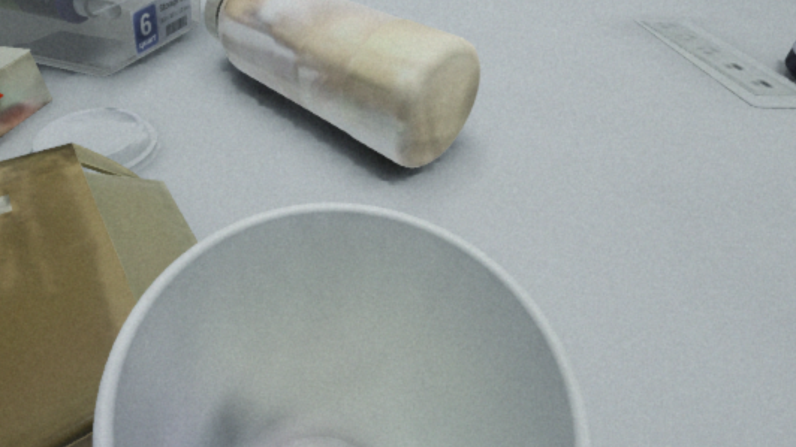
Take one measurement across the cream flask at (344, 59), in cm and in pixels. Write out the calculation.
Real size ≈ 8.5 cm
Edges: (324, 119), (363, 5)
Size in pixels = √((363 - 324)² + (119 - 5)²) = 120 px
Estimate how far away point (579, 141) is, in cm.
35.3
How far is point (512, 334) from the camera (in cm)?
10.2
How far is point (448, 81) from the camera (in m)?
0.284
